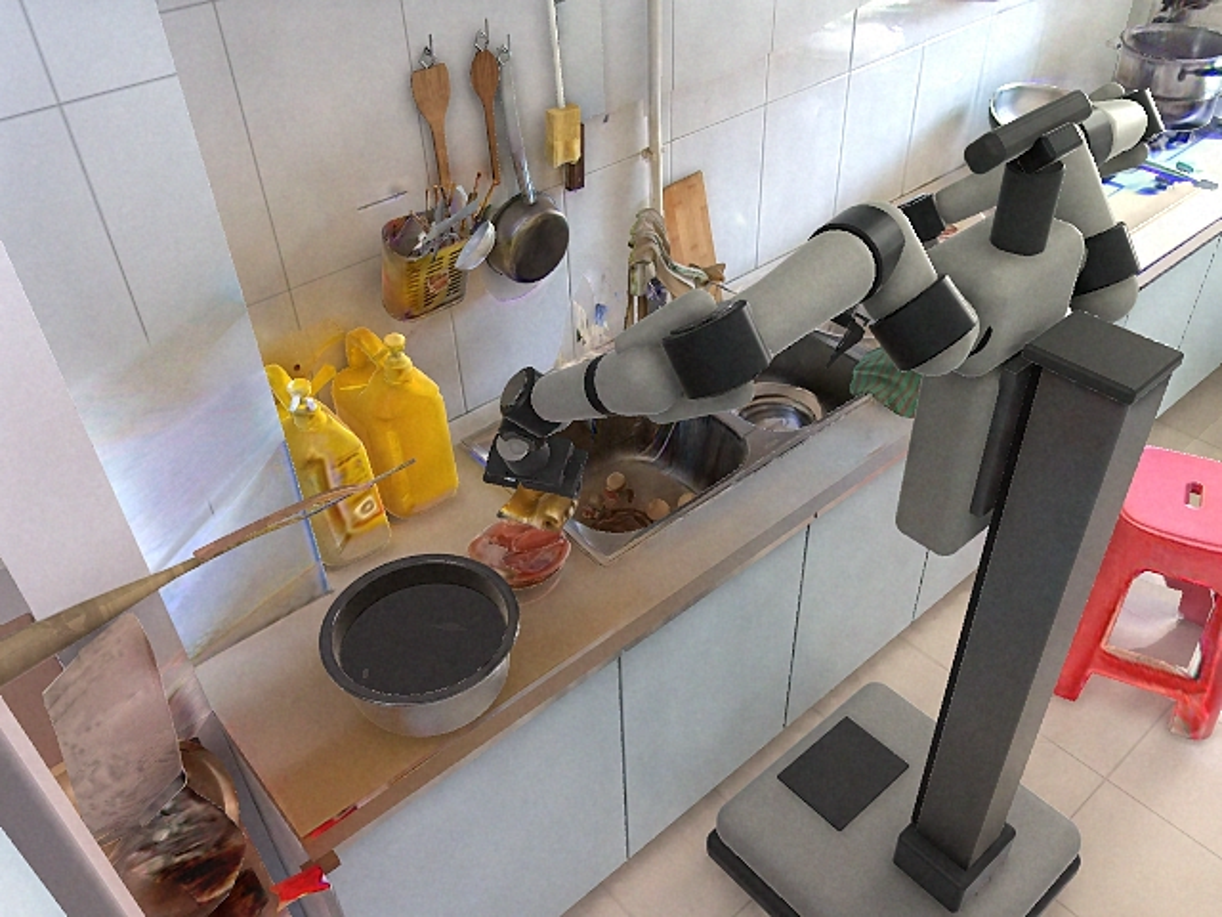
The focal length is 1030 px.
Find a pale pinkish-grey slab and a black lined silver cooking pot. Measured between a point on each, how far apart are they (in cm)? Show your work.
Pale pinkish-grey slab: pixel (105, 703), depth ≈ 110.7 cm
Black lined silver cooking pot: pixel (455, 616), depth ≈ 137.7 cm
Offset across the image ≈ 33.9 cm
Depth offset = 137.7 − 110.7 = 27.0 cm
Total distance = √(offset across the image² + depth offset²) = √(33.9² + 27.0²) = 43.3 cm
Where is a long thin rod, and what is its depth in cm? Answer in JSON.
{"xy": [41, 633], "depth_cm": 110.2}
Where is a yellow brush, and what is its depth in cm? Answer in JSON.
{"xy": [558, 132], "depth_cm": 163.7}
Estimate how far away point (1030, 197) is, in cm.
107.2
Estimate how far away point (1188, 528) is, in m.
1.950
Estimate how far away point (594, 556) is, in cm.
155.1
